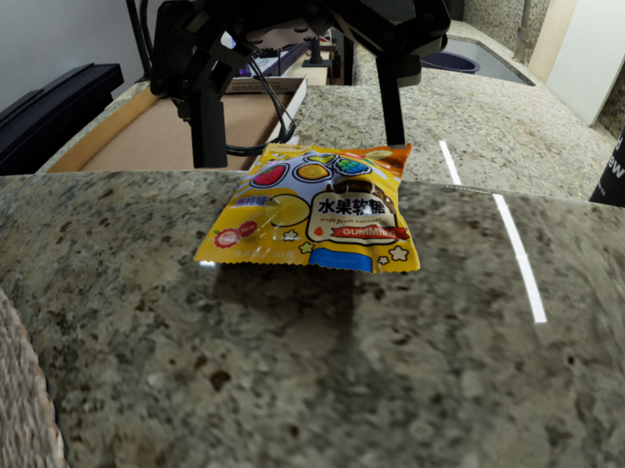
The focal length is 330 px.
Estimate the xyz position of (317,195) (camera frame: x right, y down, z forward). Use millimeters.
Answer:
(2, -17, 141)

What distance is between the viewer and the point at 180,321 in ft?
0.39

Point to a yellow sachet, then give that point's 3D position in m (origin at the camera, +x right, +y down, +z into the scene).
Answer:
(357, 222), at (0.018, -0.005, 0.128)

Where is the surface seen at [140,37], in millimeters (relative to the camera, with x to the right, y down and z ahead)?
(-592, -695, 887)

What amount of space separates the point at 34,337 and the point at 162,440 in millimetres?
85

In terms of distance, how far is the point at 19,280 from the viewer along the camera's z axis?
0.427 feet

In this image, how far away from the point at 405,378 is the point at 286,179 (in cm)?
10.0

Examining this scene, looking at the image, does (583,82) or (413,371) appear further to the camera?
(583,82)

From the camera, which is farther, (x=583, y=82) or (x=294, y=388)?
(x=583, y=82)

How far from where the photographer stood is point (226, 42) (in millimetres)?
781

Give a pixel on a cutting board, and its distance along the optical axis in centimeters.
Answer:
(582,62), 50.8 centimeters

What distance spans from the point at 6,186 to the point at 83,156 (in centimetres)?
25.7

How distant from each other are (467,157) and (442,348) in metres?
0.37

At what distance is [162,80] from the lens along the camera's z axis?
0.15 meters

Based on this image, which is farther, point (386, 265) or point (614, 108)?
point (614, 108)

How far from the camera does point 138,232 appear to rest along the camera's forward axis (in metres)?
0.15

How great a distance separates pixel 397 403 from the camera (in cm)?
9.6

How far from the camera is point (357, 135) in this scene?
1.457 feet

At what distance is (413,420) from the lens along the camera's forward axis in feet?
0.30
